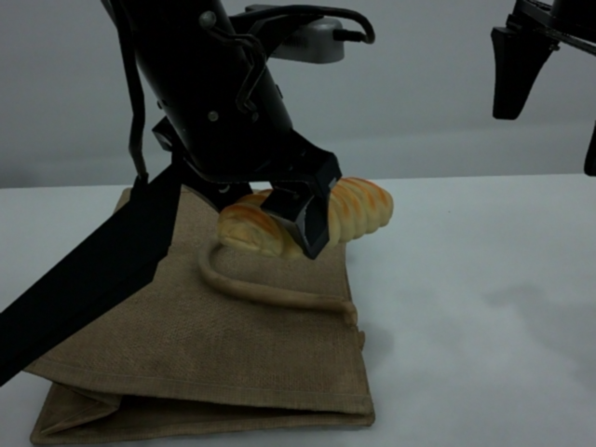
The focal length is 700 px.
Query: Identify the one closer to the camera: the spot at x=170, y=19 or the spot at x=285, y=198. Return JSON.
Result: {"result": "spot at x=170, y=19"}
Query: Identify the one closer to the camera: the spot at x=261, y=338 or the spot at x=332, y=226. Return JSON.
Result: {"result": "spot at x=332, y=226"}
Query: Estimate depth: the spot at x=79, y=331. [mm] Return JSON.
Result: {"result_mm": 568}
